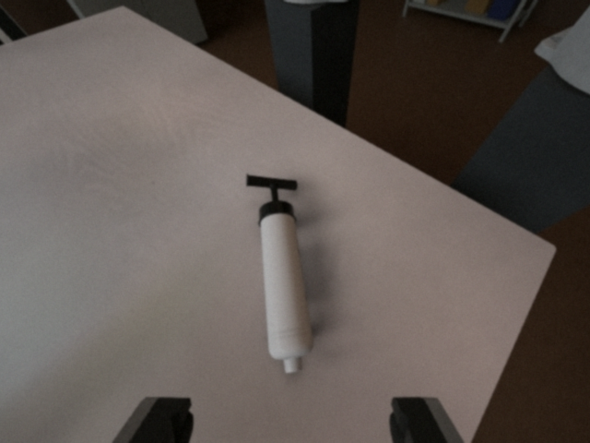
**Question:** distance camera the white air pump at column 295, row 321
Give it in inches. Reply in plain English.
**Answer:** Around 6.5 inches.

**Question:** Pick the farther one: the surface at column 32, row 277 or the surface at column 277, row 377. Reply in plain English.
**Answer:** The surface at column 32, row 277 is deeper.

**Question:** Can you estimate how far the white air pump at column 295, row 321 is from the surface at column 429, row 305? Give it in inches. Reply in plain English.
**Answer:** Roughly 4.8 inches in a straight line.

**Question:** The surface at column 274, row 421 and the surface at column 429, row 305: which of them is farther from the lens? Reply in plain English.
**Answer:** The farther one is the surface at column 429, row 305.

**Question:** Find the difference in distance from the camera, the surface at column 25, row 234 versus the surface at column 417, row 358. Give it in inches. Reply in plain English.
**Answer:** 4.2 inches more distance.

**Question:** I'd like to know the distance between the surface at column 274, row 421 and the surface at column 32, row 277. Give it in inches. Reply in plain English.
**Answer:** It comes to 11.4 inches.

